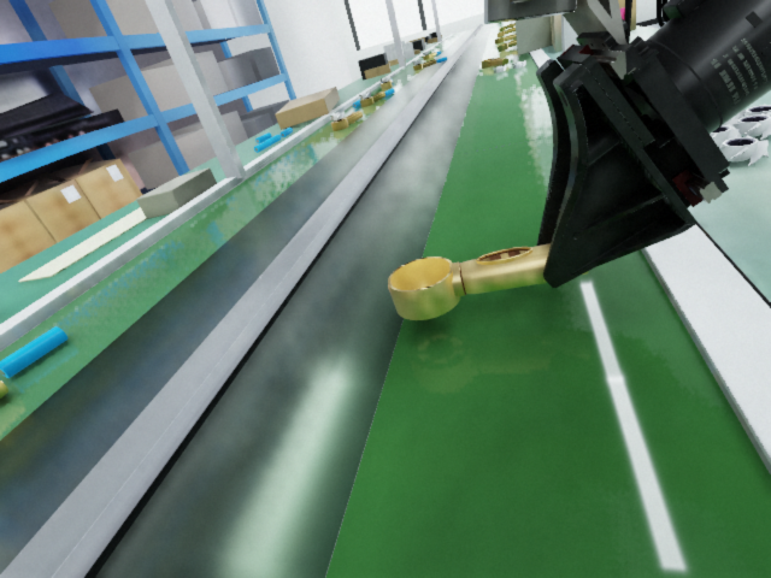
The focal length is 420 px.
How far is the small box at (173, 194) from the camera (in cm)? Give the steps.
Real size: about 16.2 cm
Endpoints: (142, 211), (212, 174)
Size in the image = sqrt((212 - 142)^2 + (211 - 174)^2) = 79 px
Distance = focal length * real size / size in the image = 420 * 16.2 / 79 = 86.1 cm
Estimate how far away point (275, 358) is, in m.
0.326
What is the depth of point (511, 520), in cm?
18.0
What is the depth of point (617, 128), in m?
0.195
